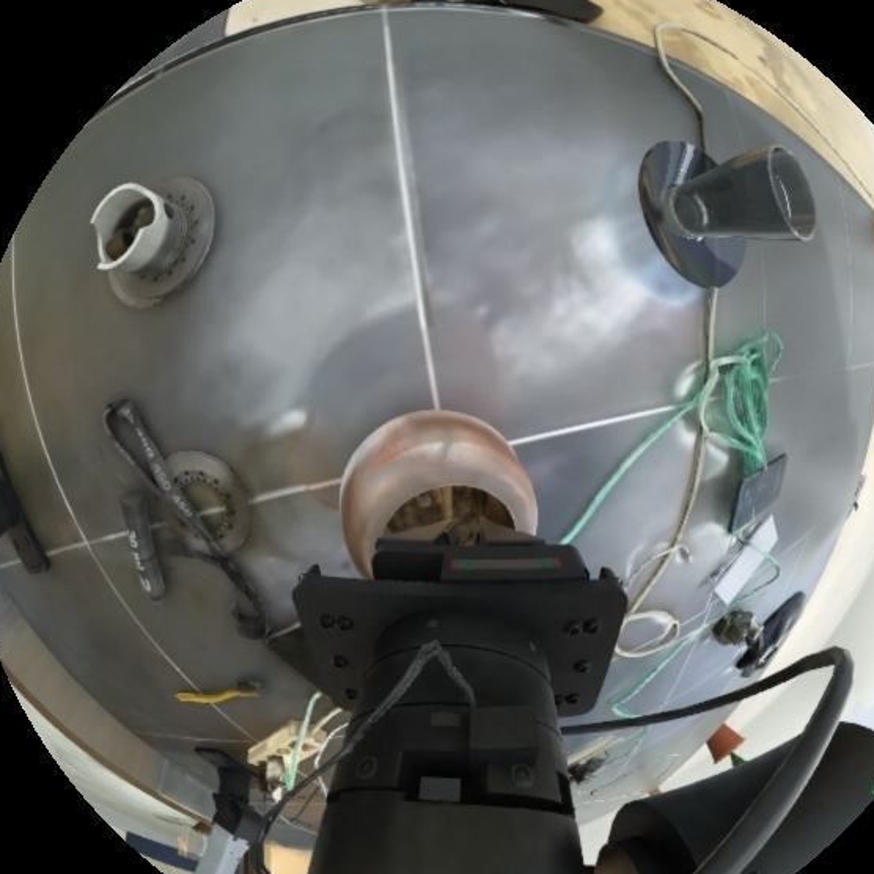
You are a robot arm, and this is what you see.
Figure out the three-component gripper-frame offset to the drinking glass at <750, 208>.
a. 19.3 cm to the right, 21.8 cm up, 1.6 cm forward
b. 19.3 cm to the right, 21.8 cm down, 1.6 cm forward
c. 19.3 cm to the left, 21.8 cm down, 1.6 cm forward
d. 19.3 cm to the left, 21.8 cm up, 1.6 cm forward
a.
Robot self-check: advance 7 cm in gripper direction; still short of the tangled green cord at <761, 414>?
a. Yes
b. No
a.
Determine whether the flat ring disc at <184, 192> is within 50 cm of the end-effector fingertips.
a. No
b. Yes
b.
What's the remaining forward stroke to the spot at <159, 407>?
a. 2.3 cm
b. 4.3 cm
a.
Looking at this frame, how far are the fingertips from the dark saucer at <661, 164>?
a. 13.0 cm
b. 34.6 cm
c. 21.2 cm
d. 8.0 cm
b.
For alignment with the tangled green cord at <761, 414>, would you move the gripper left or right?
a. right
b. left
a.
How far away along the pointing direction is the spot at <626, 112> from the gripper fingertips?
a. 6.5 cm
b. 10.1 cm
b.
Self-check: in my camera frame, up or down to aim at the tangled green cord at <761, 414>?
a. up
b. down
a.
